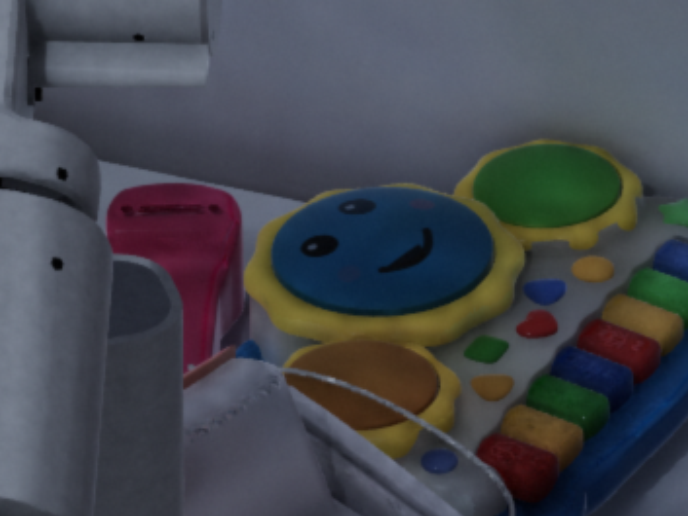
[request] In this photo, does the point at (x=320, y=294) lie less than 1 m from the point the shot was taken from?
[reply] no
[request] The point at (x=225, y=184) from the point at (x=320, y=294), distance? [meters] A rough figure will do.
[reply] 0.2
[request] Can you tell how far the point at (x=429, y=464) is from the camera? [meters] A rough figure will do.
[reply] 2.5
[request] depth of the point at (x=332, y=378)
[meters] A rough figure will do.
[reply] 2.5
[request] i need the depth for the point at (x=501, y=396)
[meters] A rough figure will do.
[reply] 2.5
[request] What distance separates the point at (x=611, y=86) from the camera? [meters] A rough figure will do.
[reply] 2.7
